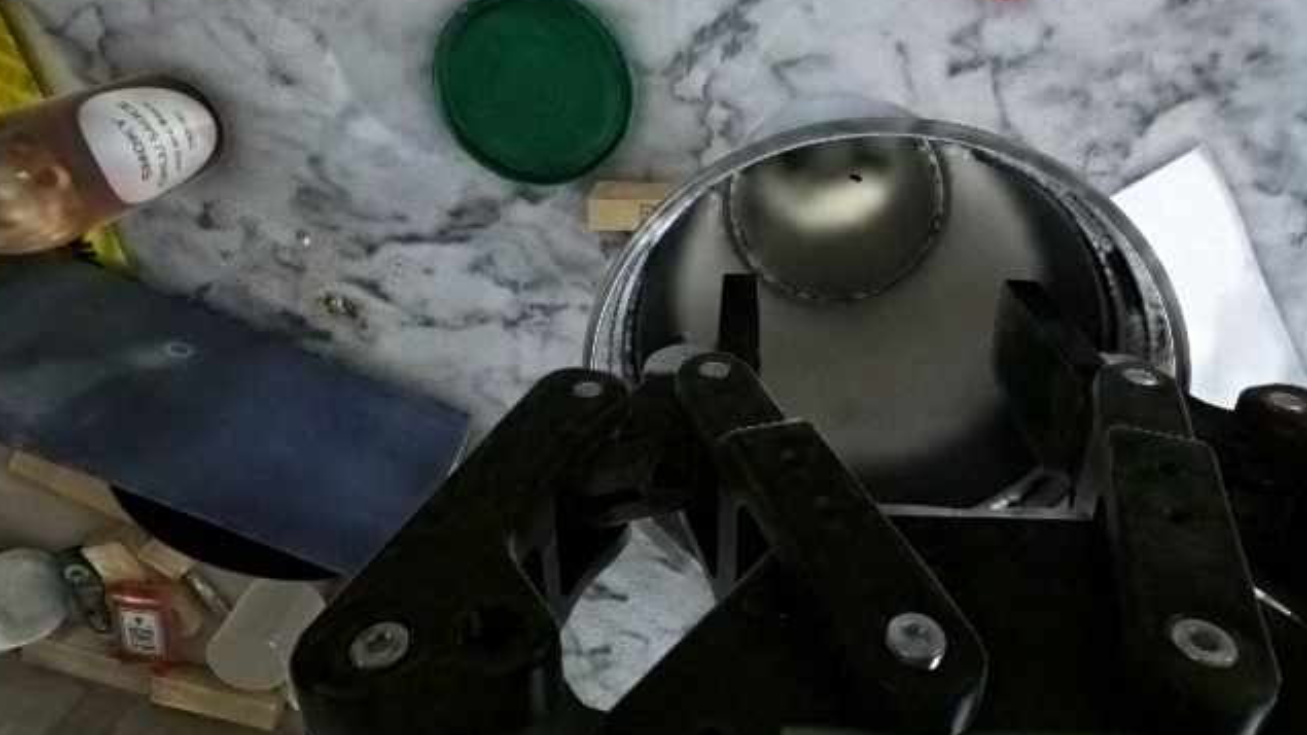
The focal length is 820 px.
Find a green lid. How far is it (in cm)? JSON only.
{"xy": [534, 64], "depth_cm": 35.1}
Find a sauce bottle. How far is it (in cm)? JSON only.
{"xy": [180, 132], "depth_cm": 33.9}
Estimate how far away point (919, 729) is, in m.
0.069
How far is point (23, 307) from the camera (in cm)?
35.6
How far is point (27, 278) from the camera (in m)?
0.371
